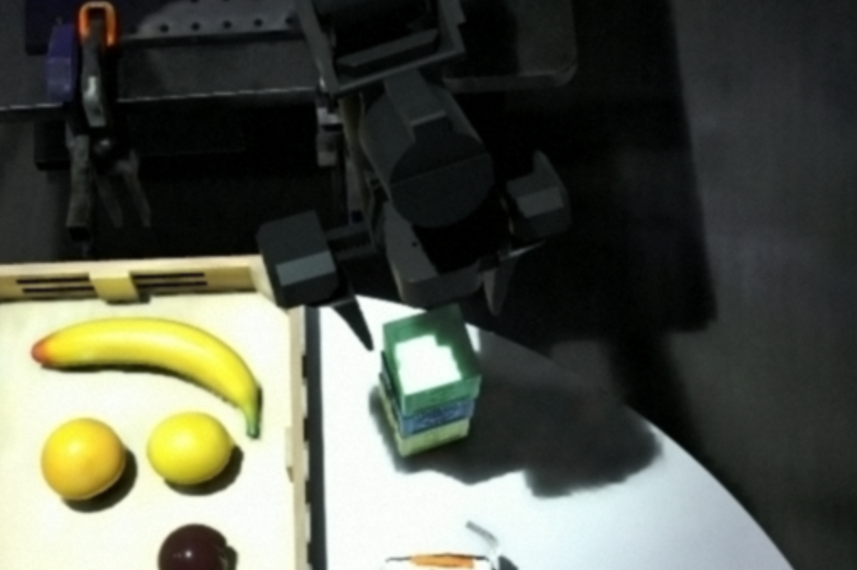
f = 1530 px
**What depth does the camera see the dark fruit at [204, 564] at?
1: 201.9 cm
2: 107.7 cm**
2

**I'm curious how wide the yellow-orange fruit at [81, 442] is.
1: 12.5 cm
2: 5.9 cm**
2

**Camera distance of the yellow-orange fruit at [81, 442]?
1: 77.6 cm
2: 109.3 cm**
2

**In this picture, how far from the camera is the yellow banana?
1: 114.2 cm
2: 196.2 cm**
1

